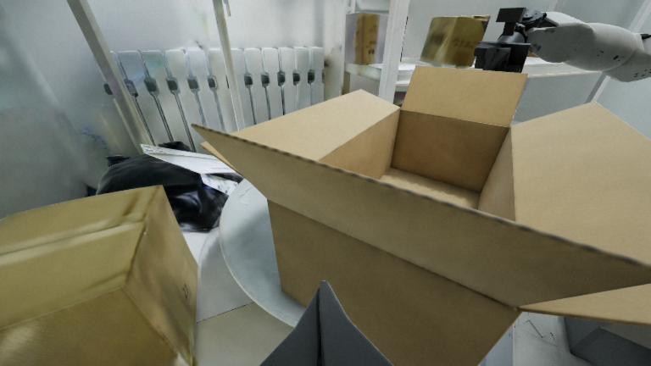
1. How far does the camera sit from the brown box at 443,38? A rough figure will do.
The camera is separated from the brown box at 443,38 by 80 centimetres.
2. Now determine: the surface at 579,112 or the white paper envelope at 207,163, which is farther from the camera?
Comparing the white paper envelope at 207,163 and the surface at 579,112, the more distant object is the white paper envelope at 207,163.
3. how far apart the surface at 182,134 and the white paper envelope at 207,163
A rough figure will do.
The distance from the surface at 182,134 to the white paper envelope at 207,163 is 35 centimetres.
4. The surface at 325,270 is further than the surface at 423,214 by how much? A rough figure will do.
Taking the surface at 423,214 as the reference, the surface at 325,270 is farther away by 15 centimetres.
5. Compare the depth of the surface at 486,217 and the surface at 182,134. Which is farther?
Of the two, the surface at 486,217 and the surface at 182,134, the farther is the surface at 182,134.
